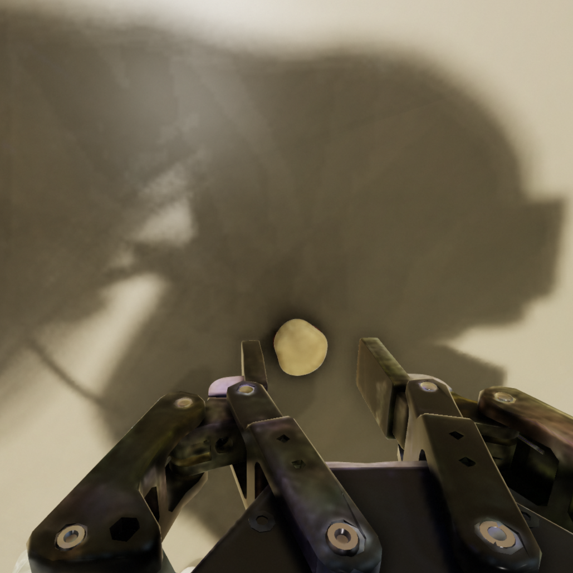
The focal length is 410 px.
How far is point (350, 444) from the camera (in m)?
0.202
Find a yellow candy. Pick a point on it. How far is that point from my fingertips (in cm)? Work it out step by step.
Where the fingertips would meet: at (307, 360), depth ≈ 17.0 cm
Yellow candy: at (295, 342), depth ≈ 17.4 cm
Forward = object depth - fingertip depth = 17.4 - 17.0 = 0.4 cm
Right of the fingertips ≈ -0.4 cm
Down from the fingertips ≈ -0.7 cm
Total distance = sqrt(forward^2 + right^2 + down^2) = sqrt(0.4^2 + (-0.4)^2 + (-0.7)^2) = 0.9 cm
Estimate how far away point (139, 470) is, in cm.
9.1
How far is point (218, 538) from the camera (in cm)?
22.3
